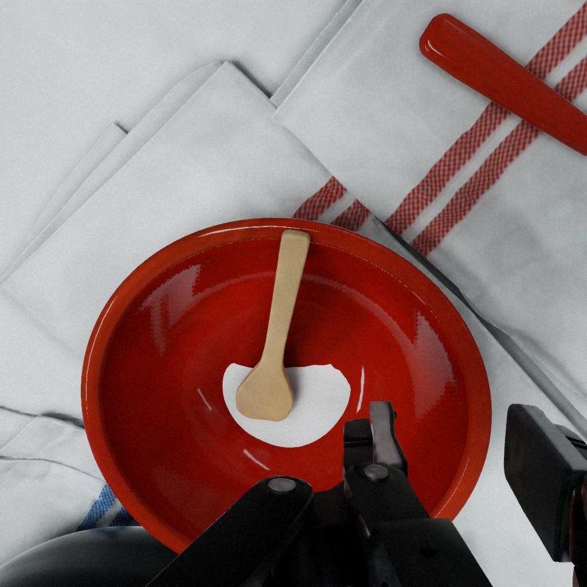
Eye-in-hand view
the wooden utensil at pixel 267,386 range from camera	10.7 in
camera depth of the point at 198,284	9.8 in
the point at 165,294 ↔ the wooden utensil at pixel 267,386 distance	2.5 in
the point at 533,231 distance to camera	9.9 in
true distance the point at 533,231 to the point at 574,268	1.0 in
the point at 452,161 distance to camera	9.7 in
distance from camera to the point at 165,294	9.5 in
